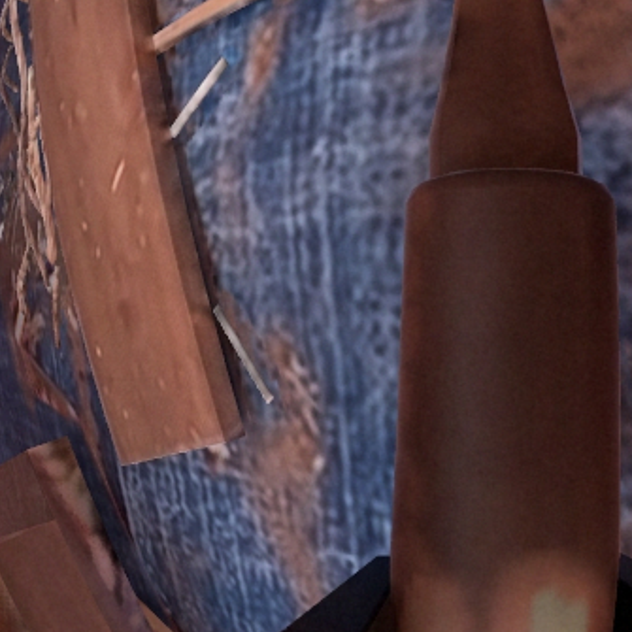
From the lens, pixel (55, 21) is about 22.7 centimetres away.
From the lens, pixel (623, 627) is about 7.5 centimetres away.
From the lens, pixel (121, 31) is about 19.2 centimetres away.
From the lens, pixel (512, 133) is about 7.2 centimetres away.
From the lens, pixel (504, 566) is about 6.6 centimetres away.
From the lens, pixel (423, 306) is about 7.4 centimetres away.
